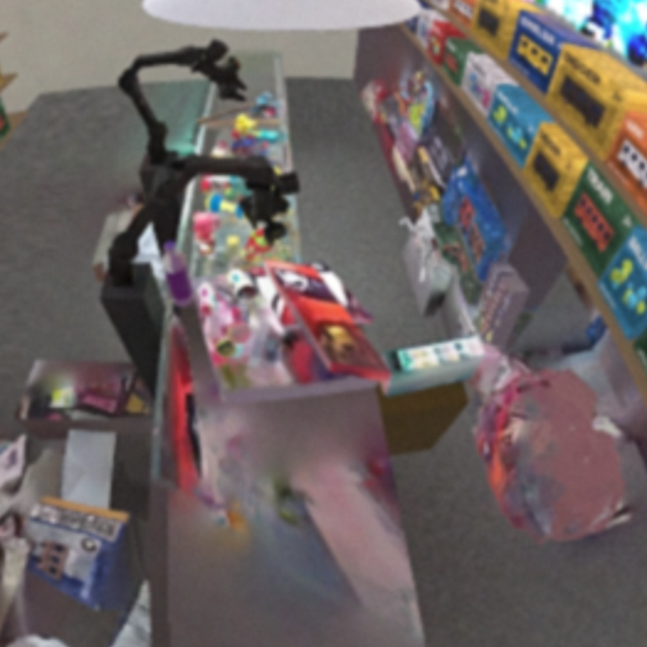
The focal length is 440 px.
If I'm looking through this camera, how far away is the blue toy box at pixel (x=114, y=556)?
130 cm

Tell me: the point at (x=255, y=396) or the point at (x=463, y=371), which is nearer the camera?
The point at (x=255, y=396)

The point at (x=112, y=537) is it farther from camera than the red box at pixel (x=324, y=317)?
Yes

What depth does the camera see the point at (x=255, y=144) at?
162 cm

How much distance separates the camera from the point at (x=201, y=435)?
97 cm

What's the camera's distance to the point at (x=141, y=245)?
224 cm

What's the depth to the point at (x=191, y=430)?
98 cm

